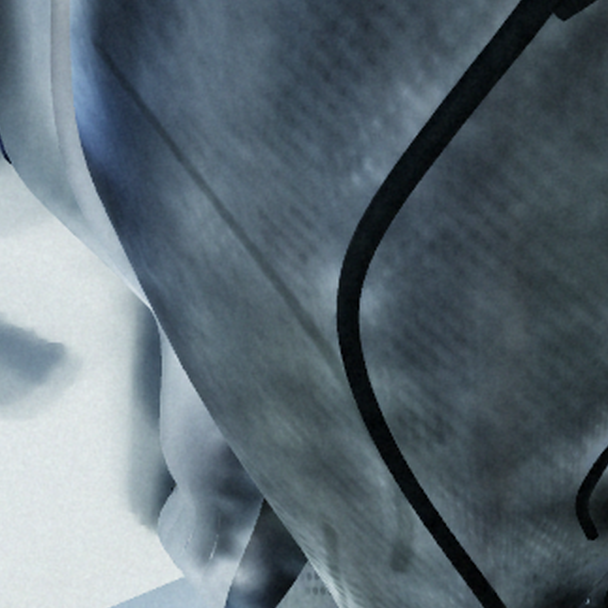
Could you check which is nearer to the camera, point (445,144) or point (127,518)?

point (445,144)

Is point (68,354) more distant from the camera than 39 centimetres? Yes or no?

no

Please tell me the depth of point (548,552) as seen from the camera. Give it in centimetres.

9.1 centimetres

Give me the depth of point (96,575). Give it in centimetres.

26.8 centimetres

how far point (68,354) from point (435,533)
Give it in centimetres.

9.2 centimetres

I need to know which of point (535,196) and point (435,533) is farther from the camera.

point (435,533)

